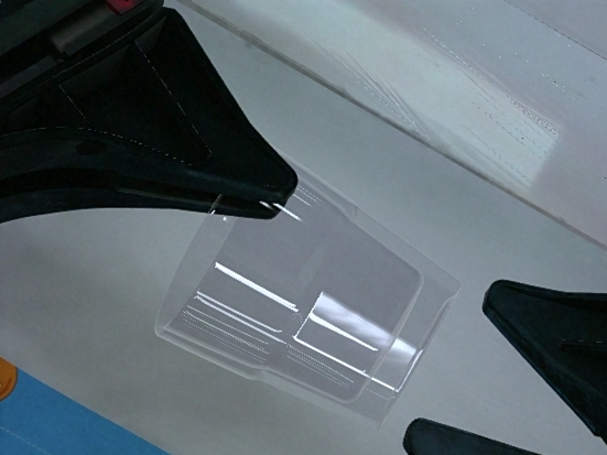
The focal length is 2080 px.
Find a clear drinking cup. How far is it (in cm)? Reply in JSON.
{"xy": [359, 296], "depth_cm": 74.9}
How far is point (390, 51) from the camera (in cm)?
110.7
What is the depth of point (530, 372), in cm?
101.2
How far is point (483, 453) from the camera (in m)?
0.826
